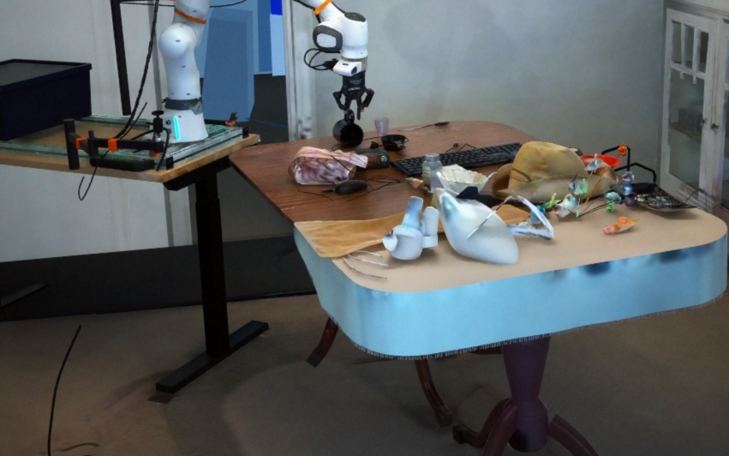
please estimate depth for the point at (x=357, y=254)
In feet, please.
9.5 ft
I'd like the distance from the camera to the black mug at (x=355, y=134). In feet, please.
13.1 ft
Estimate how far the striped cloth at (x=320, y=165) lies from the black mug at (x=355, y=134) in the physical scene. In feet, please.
1.7 ft
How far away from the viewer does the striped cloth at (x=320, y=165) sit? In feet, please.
11.5 ft
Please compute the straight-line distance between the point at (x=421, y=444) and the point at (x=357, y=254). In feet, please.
3.2 ft
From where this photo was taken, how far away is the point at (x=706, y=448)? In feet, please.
11.7 ft
